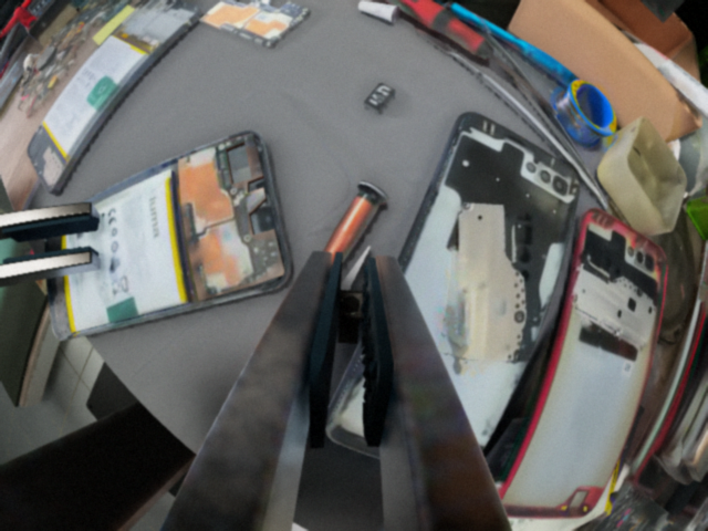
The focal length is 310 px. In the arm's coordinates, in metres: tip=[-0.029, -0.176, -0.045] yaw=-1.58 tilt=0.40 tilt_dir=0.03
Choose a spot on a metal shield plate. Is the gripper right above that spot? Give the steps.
Metal shield plate: at (498, 328)
Spot straight below the gripper: (352, 286)
Error right in the image ~ 0.061 m
Error up in the image ~ -0.013 m
Image right, in the arm's axes = (cos(yaw), sin(yaw)) = (cos(-1.58), sin(-1.58)) = (-0.009, -1.000)
Image up, in the arm's axes = (-sin(yaw), cos(yaw)) = (1.000, -0.009)
Move = error right * image right + error up * image up = 0.061 * (-0.009, -1.000) + (-0.013) * (1.000, -0.009) = (-0.014, -0.061) m
Goal = tip + move = (-0.029, -0.176) + (-0.014, -0.061) = (-0.043, -0.237) m
Length of the move = sqrt((-0.014)**2 + (-0.061)**2) = 0.063 m
Lined up (within 0.02 m)? 0.063 >= 0.02, so no
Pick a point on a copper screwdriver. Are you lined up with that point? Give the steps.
Copper screwdriver: at (343, 236)
Spot straight below the gripper: (352, 286)
Error right in the image ~ -0.005 m
Error up in the image ~ 0.019 m
Image right, in the arm's axes = (cos(yaw), sin(yaw)) = (cos(-1.58), sin(-1.58)) = (-0.009, -1.000)
Image up, in the arm's axes = (-sin(yaw), cos(yaw)) = (1.000, -0.009)
Move = error right * image right + error up * image up = -0.005 * (-0.009, -1.000) + 0.019 * (1.000, -0.009) = (0.019, 0.005) m
Goal = tip + move = (-0.029, -0.176) + (0.019, 0.005) = (-0.010, -0.171) m
Length of the move = sqrt(0.019**2 + 0.005**2) = 0.01965 m
Lined up (within 0.02 m)? 0.01965 < 0.02, so yes
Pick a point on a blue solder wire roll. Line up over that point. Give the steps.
Blue solder wire roll: at (580, 131)
Spot straight below the gripper: (352, 286)
Error right in the image ~ 0.115 m
Error up in the image ~ 0.088 m
Image right, in the arm's axes = (cos(yaw), sin(yaw)) = (cos(-1.58), sin(-1.58)) = (-0.009, -1.000)
Image up, in the arm's axes = (-sin(yaw), cos(yaw)) = (1.000, -0.009)
Move = error right * image right + error up * image up = 0.115 * (-0.009, -1.000) + 0.088 * (1.000, -0.009) = (0.087, -0.116) m
Goal = tip + move = (-0.029, -0.176) + (0.087, -0.116) = (0.058, -0.292) m
Length of the move = sqrt(0.087**2 + (-0.116)**2) = 0.145 m
Lined up before the move (within 0.02 m)? 0.145 >= 0.02, so no
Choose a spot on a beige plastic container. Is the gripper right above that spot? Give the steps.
Beige plastic container: at (634, 168)
Spot straight below the gripper: (352, 286)
Error right in the image ~ 0.163 m
Error up in the image ~ 0.078 m
Image right, in the arm's axes = (cos(yaw), sin(yaw)) = (cos(-1.58), sin(-1.58)) = (-0.009, -1.000)
Image up, in the arm's axes = (-sin(yaw), cos(yaw)) = (1.000, -0.009)
Move = error right * image right + error up * image up = 0.163 * (-0.009, -1.000) + 0.078 * (1.000, -0.009) = (0.077, -0.164) m
Goal = tip + move = (-0.029, -0.176) + (0.077, -0.164) = (0.048, -0.340) m
Length of the move = sqrt(0.077**2 + (-0.164)**2) = 0.181 m
Lined up (within 0.02 m)? 0.181 >= 0.02, so no
